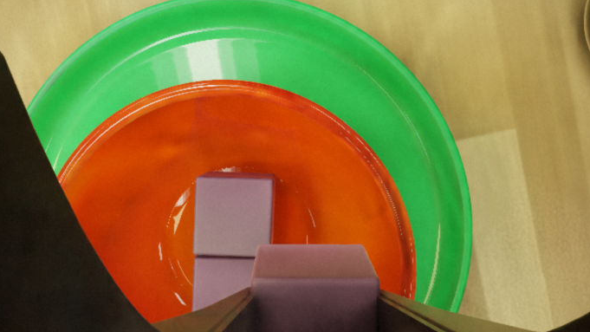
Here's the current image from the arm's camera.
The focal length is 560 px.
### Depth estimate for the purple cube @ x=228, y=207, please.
0.183 meters

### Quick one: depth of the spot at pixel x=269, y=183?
0.182 meters

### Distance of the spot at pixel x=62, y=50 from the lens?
0.242 meters

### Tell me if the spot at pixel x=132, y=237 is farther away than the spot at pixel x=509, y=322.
no

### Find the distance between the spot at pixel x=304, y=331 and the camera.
0.114 meters

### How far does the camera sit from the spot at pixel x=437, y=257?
0.216 meters

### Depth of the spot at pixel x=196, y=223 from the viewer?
0.183 meters

